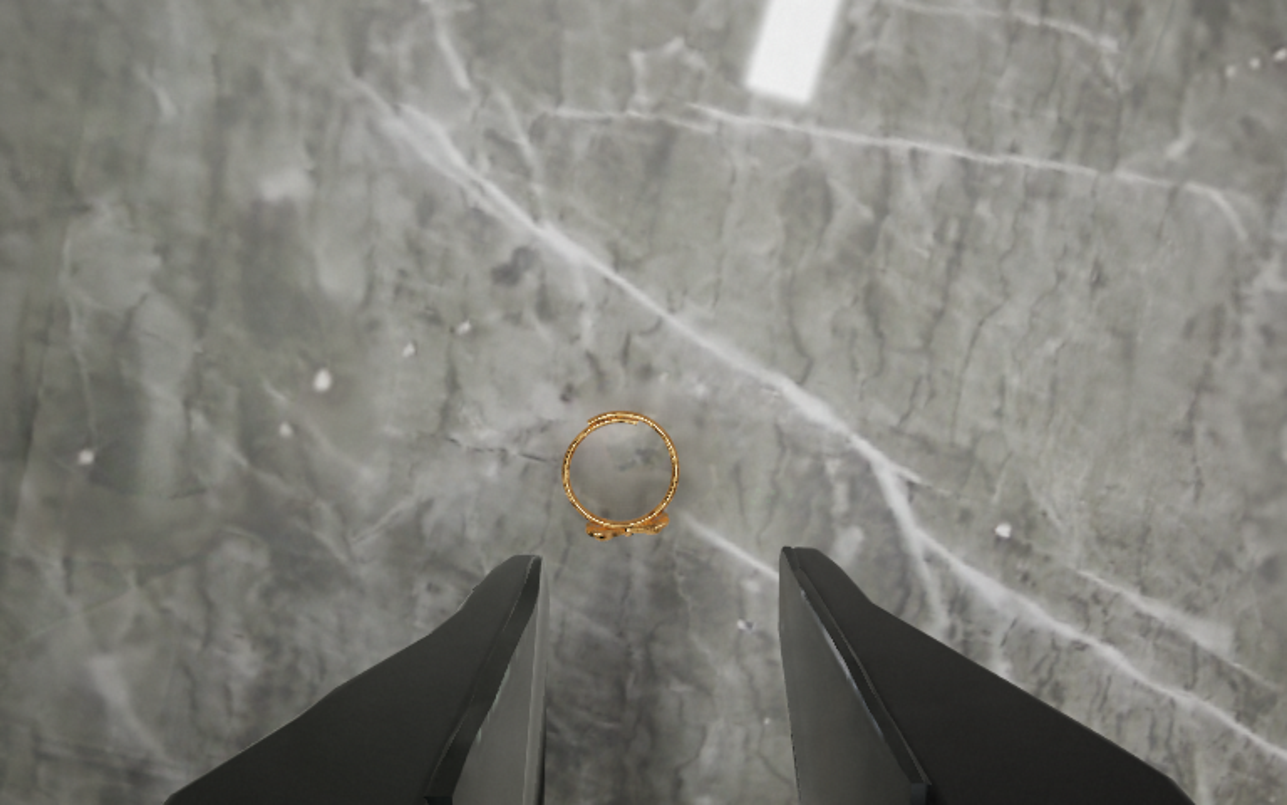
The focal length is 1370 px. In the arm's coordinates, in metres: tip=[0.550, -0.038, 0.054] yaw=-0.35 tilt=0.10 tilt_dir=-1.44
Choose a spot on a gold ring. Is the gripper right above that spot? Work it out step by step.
Gold ring: pixel (607, 529)
Where the gripper would land: (648, 500)
Gap right in the picture ≈ -0.008 m
Gap up in the picture ≈ -0.003 m
Picture right, in the arm's axes = (cos(yaw), sin(yaw)) = (cos(-0.35), sin(-0.35)) = (0.939, -0.343)
Picture up, in the arm's axes = (-sin(yaw), cos(yaw)) = (0.343, 0.939)
Move = gap right · picture right + gap up · picture up = -0.008 · (0.939, -0.343) + (-0.003) · (0.343, 0.939) = (-0.009, 0.000) m
New position = tip + move = (0.550, -0.038) + (-0.009, 0.000) = (0.541, -0.038) m
Length of the move = √((-0.009)² + 0.000²) = 0.009 m
Lined up (within 0.02 m)? 0.009 < 0.02, so yes
